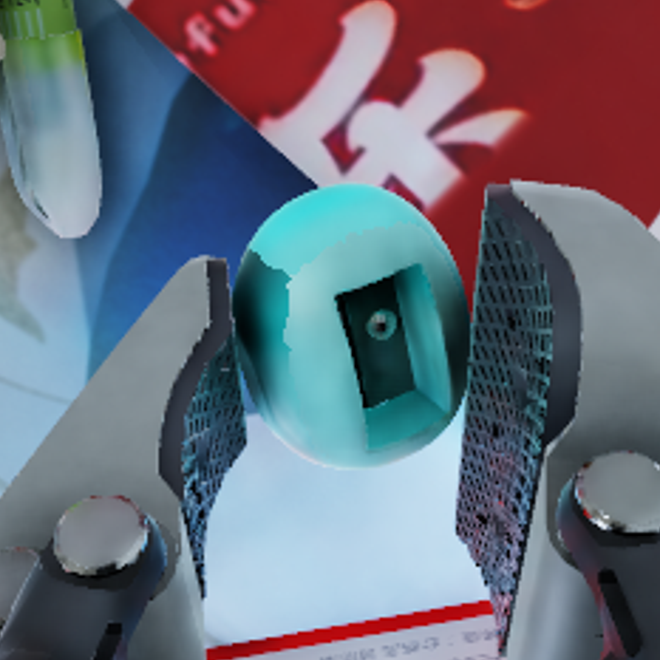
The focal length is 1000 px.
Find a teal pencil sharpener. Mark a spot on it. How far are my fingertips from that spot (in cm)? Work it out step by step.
Where the fingertips would meet: at (351, 270), depth ≈ 13.2 cm
Teal pencil sharpener: at (352, 397), depth ≈ 11.6 cm
Ahead = object depth - fingertip depth = 11.6 - 13.2 = -1.6 cm
Right of the fingertips ≈ -0.1 cm
Down from the fingertips ≈ 1.6 cm
Distance = √(ahead² + right² + down²) = √((-1.6)² + (-0.1)² + 1.6²) = 2.3 cm
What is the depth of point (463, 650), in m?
0.293
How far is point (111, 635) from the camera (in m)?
0.081
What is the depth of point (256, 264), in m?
0.117
